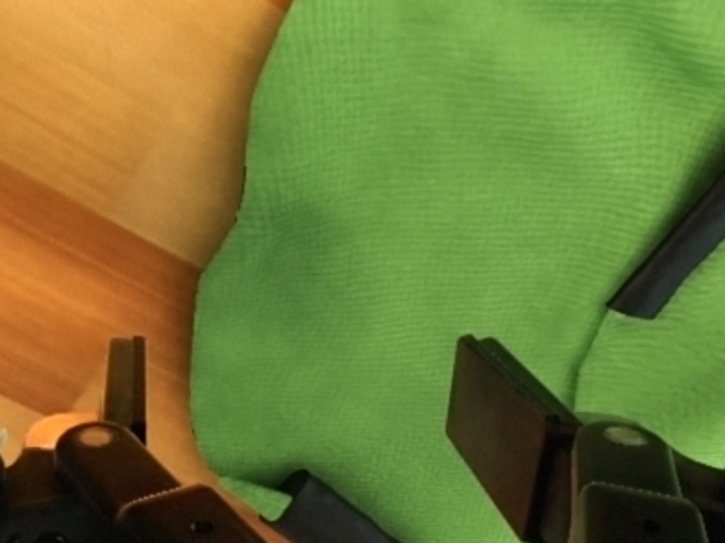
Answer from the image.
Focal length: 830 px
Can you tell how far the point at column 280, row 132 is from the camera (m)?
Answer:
0.177 m
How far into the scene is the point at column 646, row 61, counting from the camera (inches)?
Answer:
7.8 in
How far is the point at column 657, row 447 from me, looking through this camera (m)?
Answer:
0.129 m
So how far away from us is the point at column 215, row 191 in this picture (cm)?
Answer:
19.3 cm
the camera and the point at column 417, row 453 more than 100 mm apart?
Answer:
yes
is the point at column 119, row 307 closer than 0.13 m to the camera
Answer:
no
